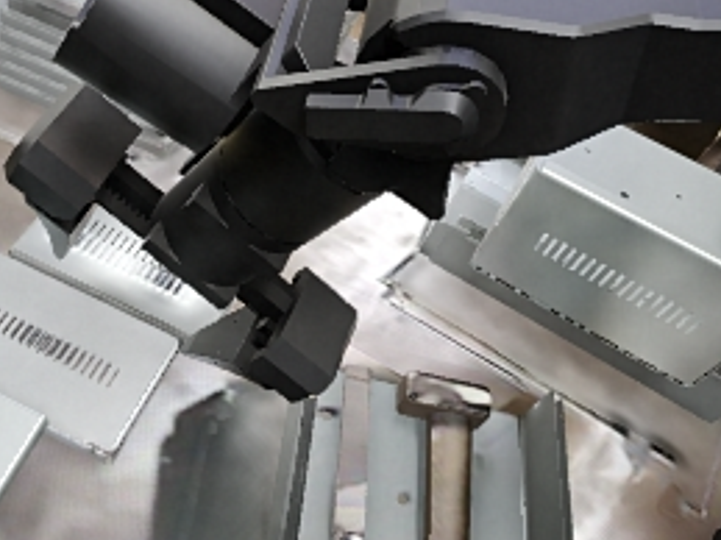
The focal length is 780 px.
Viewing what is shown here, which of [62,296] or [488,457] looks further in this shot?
[488,457]

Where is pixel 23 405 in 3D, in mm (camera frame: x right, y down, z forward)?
(-220, 88, 471)

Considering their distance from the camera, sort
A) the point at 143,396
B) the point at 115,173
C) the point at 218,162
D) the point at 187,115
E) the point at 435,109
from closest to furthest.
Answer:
the point at 435,109
the point at 187,115
the point at 218,162
the point at 115,173
the point at 143,396

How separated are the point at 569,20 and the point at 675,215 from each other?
0.53 meters

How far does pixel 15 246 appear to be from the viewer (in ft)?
1.82

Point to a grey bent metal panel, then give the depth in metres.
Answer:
(552, 204), 0.548 metres

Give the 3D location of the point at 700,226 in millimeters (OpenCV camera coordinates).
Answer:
(276, -34, 718)

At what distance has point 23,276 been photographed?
1.774 ft

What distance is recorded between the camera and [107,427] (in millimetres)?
493

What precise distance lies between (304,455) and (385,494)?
0.09 meters

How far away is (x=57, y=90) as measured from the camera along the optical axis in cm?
64.9

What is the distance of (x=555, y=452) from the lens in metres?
0.55

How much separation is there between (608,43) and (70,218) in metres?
0.23

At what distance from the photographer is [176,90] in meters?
0.26

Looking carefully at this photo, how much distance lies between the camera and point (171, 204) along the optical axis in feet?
1.10

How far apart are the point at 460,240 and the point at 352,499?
238 mm

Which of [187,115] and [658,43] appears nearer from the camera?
[658,43]

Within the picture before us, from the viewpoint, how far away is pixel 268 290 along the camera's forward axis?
1.248 ft
